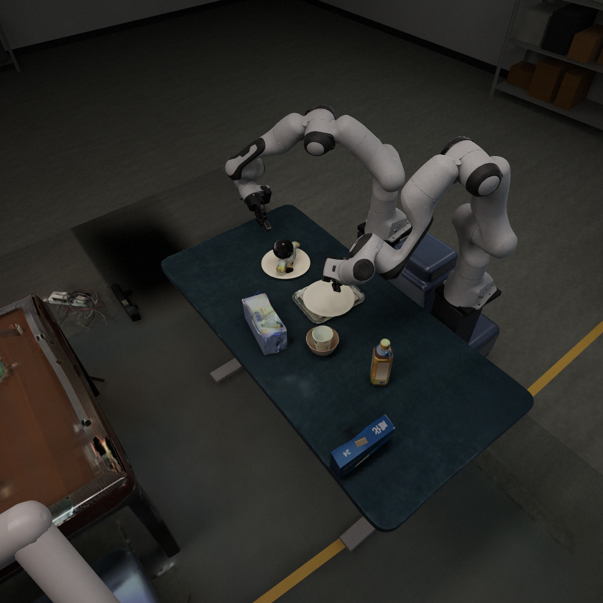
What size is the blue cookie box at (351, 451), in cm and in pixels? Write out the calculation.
True size ≈ 23.0 cm
Edge pixels: (331, 469), (390, 421)
Size in the image = √((390 - 331)² + (469 - 421)²) = 76 px
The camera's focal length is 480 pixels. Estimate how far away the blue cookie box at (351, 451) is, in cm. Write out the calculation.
Depth = focal length × true size / size in the image = 480 × 23.0 / 76 = 145.3 cm
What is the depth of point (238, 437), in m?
2.351
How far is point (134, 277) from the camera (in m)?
3.119
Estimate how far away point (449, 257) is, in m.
2.082
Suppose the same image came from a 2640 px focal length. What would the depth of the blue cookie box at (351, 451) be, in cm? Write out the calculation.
Depth = focal length × true size / size in the image = 2640 × 23.0 / 76 = 798.9 cm
